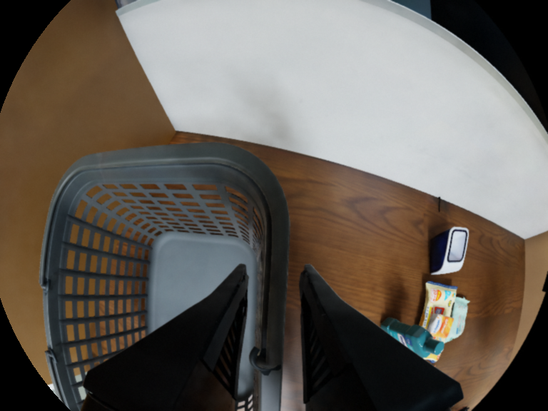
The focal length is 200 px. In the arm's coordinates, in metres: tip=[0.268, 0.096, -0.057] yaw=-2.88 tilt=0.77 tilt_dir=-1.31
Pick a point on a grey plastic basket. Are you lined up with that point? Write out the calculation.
Grey plastic basket: at (182, 265)
Going straight down, the gripper lands at: (274, 276)
Error right in the image ≈ -0.186 m
Error up in the image ≈ -0.002 m
Image right, in the arm's axes = (cos(yaw), sin(yaw)) = (cos(-2.88), sin(-2.88)) = (-0.966, -0.259)
Image up, in the arm's axes = (-sin(yaw), cos(yaw)) = (0.259, -0.966)
Move = error right × image right + error up × image up = -0.186 × (-0.966, -0.259) + (-0.002) × (0.259, -0.966) = (0.179, 0.050) m
New position = tip + move = (0.268, 0.096) + (0.179, 0.050) = (0.447, 0.146) m
Distance to move = √(0.179² + 0.050²) = 0.186 m
Lined up (within 0.02 m)? 0.186 ≥ 0.02, so no
